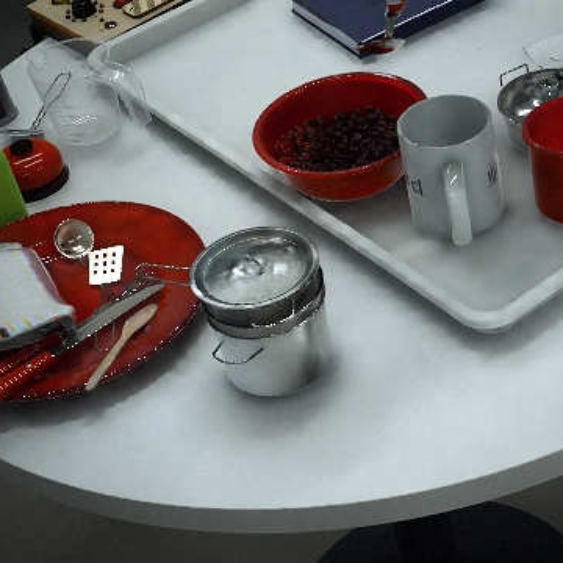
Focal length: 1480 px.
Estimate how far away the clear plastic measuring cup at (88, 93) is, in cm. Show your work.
Physical span ≈ 10.7 cm
Endpoints: (72, 39), (103, 140)
Span in pixels = √((103 − 72)² + (140 − 39)²) = 106 px
Distance from the camera = focal length × physical span / span in pixels = 1480 × 10.7 / 106 = 149.4 cm
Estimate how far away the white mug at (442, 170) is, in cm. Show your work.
Physical span ≈ 8.0 cm
Endpoints: (405, 176), (498, 163)
Span in pixels = √((498 − 405)² + (176 − 163)²) = 94 px
Distance from the camera = focal length × physical span / span in pixels = 1480 × 8.0 / 94 = 126.0 cm
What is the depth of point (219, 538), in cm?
204.0
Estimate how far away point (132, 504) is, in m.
1.102
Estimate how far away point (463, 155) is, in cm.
122.4
